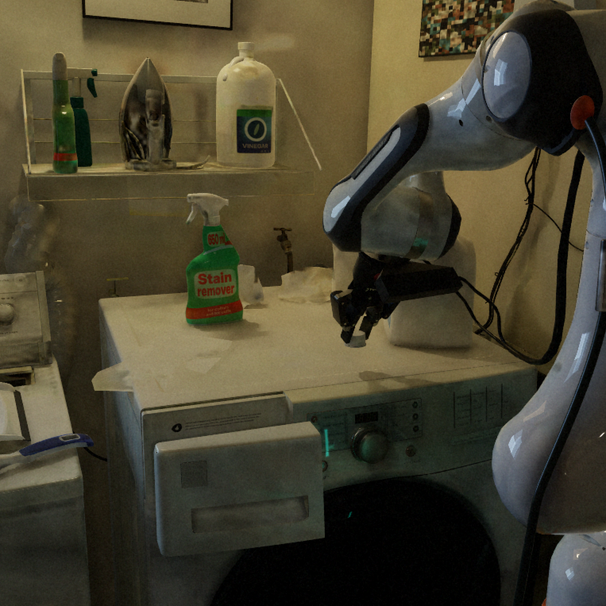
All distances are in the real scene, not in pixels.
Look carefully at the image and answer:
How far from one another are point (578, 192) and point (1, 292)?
114.4 centimetres

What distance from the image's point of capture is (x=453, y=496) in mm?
1236

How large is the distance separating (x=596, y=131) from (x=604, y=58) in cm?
7.3

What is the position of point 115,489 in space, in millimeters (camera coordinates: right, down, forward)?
(-407, 405, 1582)

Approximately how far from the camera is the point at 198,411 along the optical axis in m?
1.083

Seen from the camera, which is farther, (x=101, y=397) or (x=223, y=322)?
(x=101, y=397)

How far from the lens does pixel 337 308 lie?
1.145m

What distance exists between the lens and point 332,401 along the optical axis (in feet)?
3.677

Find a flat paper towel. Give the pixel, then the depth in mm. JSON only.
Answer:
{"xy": [152, 355], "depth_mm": 1285}

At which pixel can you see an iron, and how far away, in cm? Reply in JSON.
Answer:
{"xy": [148, 98], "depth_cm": 159.5}

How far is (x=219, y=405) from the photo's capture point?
109.2 centimetres

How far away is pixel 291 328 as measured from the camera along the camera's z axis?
1463 mm

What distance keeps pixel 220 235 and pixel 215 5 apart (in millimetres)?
704

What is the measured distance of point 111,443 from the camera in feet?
5.274

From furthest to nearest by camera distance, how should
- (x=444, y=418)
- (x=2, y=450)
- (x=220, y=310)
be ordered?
1. (x=220, y=310)
2. (x=444, y=418)
3. (x=2, y=450)

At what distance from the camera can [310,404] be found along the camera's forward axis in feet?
3.640

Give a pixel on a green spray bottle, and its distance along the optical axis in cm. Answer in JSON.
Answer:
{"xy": [218, 275], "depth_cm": 145.2}

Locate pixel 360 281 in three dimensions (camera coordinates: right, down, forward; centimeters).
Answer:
(8.9, -3.3, 113.0)

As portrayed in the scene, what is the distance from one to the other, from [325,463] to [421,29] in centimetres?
111.7

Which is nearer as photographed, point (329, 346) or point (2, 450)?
point (2, 450)

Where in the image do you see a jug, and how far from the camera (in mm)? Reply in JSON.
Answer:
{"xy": [252, 106], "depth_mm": 1733}
